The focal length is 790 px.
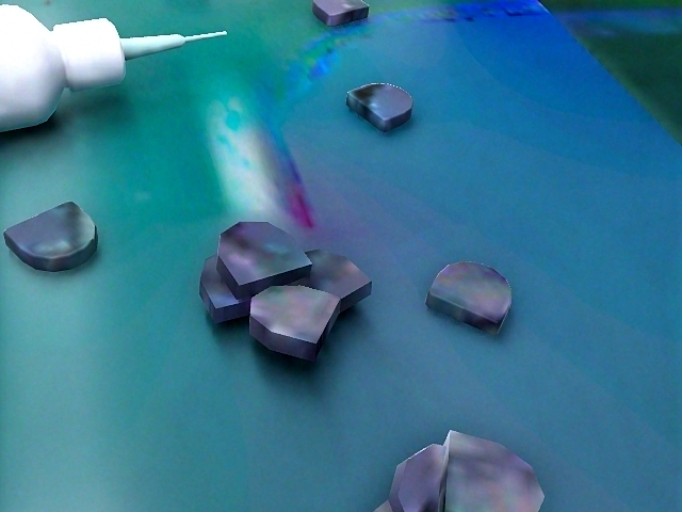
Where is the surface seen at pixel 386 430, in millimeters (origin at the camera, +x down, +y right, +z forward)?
(36, 9, 163)

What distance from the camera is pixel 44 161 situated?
213mm

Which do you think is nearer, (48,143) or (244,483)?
(244,483)

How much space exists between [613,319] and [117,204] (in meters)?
0.13

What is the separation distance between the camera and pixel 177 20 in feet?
0.91

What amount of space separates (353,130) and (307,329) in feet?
0.31

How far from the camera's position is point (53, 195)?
0.667ft

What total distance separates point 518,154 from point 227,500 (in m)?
0.14

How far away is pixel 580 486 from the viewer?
0.16 meters

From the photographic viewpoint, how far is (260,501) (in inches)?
5.82

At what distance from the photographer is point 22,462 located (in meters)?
0.15

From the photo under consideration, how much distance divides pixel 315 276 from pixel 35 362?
62 mm

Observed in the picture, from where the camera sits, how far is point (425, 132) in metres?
0.24

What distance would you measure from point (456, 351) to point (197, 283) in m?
0.06

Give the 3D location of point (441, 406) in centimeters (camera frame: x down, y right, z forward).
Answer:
(3.2, 2.2, 16.8)

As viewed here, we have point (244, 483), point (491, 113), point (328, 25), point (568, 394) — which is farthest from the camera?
point (328, 25)

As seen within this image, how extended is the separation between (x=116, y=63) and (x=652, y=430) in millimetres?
165

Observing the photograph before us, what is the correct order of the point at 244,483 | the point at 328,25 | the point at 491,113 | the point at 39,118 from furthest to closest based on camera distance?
the point at 328,25
the point at 491,113
the point at 39,118
the point at 244,483

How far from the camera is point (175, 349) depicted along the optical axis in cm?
17.2

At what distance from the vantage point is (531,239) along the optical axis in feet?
0.69

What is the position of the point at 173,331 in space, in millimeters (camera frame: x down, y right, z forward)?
(17, -37, 175)

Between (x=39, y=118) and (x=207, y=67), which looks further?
(x=207, y=67)

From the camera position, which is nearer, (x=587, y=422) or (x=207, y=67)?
(x=587, y=422)
